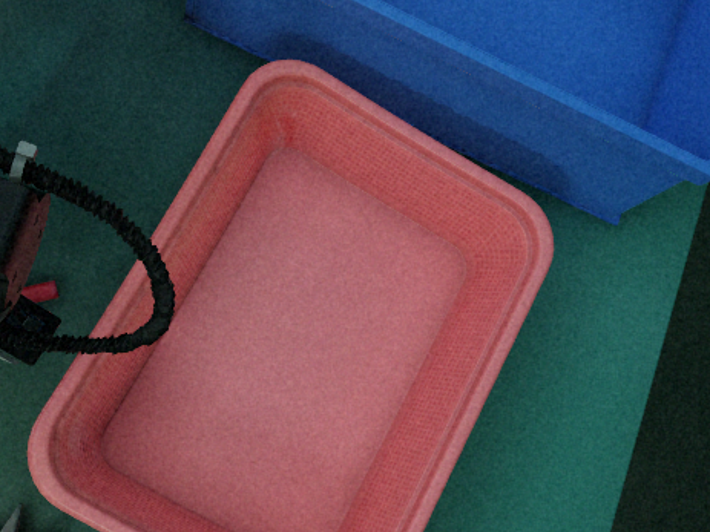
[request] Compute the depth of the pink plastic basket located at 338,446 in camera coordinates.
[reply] Around 609 mm.
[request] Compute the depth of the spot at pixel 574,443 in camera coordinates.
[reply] Around 654 mm.
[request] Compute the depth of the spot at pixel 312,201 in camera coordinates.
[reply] Around 638 mm.
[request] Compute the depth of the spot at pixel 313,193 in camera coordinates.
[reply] Around 639 mm.
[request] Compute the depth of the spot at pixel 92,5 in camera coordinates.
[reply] Around 639 mm.
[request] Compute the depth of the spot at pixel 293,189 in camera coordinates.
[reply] Around 637 mm.
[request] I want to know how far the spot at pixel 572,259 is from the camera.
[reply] Around 682 mm.
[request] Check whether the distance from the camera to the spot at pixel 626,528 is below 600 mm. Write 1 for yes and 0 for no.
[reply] 0
